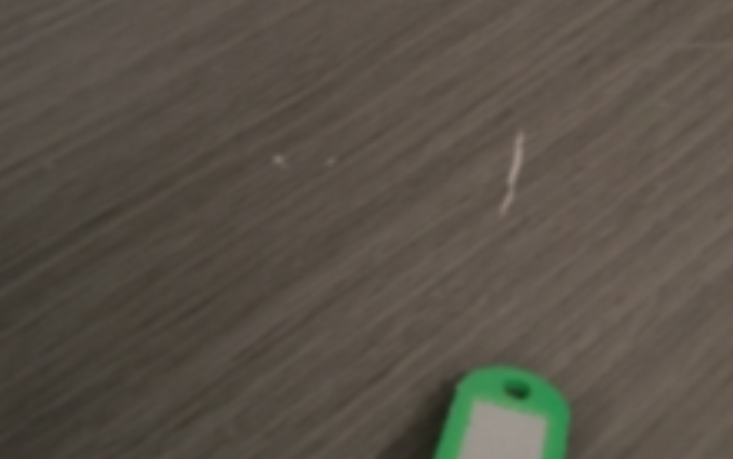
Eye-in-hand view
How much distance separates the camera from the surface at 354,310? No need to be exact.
15 cm
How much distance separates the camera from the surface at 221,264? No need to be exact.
17 cm
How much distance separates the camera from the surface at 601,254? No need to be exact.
15 cm
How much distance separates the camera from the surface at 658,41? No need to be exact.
17 cm
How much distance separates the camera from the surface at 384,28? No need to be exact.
20 cm
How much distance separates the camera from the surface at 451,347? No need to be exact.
15 cm
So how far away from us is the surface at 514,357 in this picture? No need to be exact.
14 cm
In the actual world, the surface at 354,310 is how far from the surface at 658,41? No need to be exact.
11 cm
